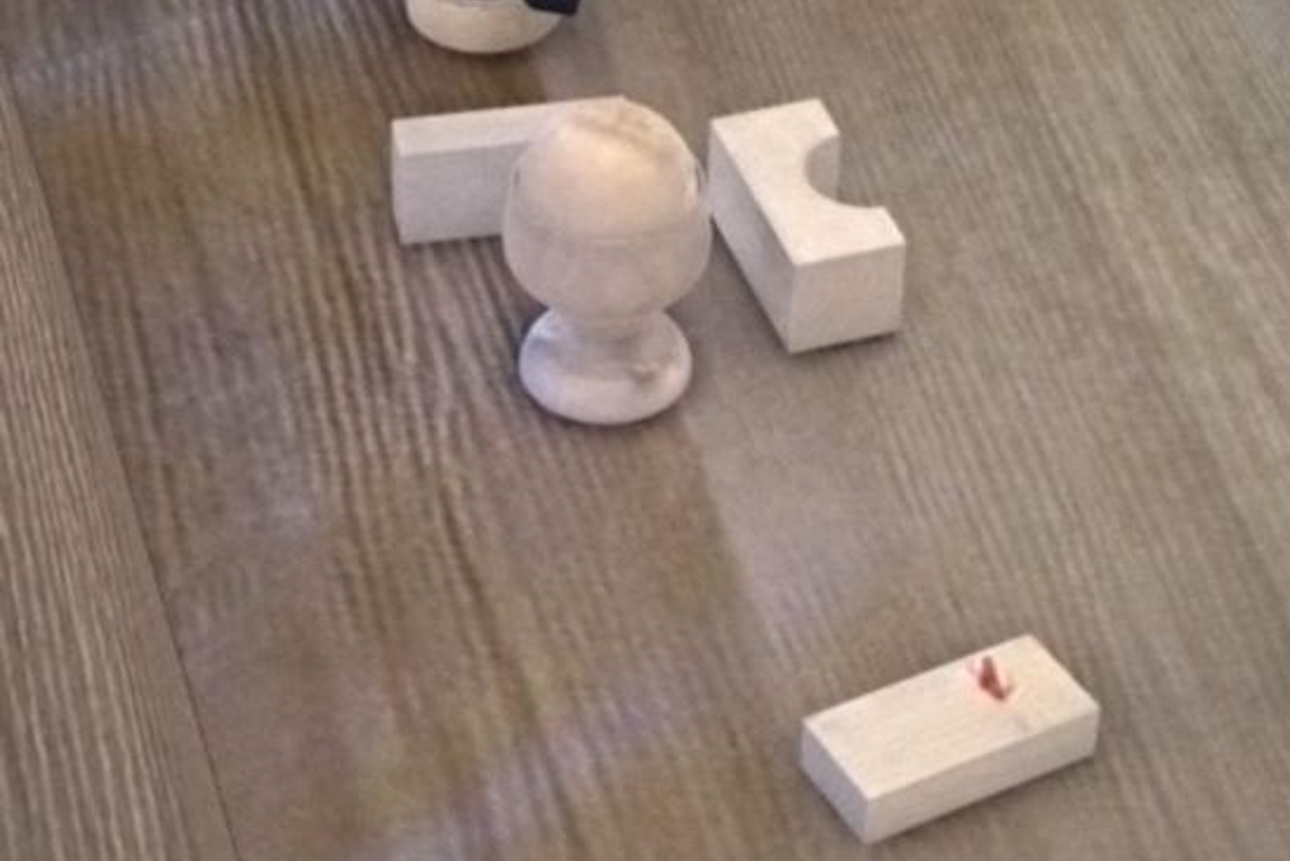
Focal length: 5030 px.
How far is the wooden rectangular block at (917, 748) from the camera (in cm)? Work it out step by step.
Physical span ≈ 6.3 cm
Edges: (820, 787), (1078, 684)
Apparent span = sqrt((1078 - 820)^2 + (787 - 684)^2) = 278 px
Depth = focal length * physical span / apparent span = 5030 * 6.3 / 278 = 114.0 cm
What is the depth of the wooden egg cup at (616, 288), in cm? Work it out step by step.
Physical span ≈ 4.0 cm
Edges: (523, 287), (690, 289)
Apparent span = sqrt((690 - 523)^2 + (289 - 287)^2) = 167 px
Depth = focal length * physical span / apparent span = 5030 * 4.0 / 167 = 120.5 cm
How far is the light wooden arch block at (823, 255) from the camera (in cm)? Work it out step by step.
Physical span ≈ 6.8 cm
Edges: (743, 113), (869, 337)
Apparent span = sqrt((869 - 743)^2 + (337 - 113)^2) = 257 px
Depth = focal length * physical span / apparent span = 5030 * 6.8 / 257 = 133.1 cm
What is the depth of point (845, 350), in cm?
124.4
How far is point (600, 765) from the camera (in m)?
1.127
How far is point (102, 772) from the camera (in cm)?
93.2
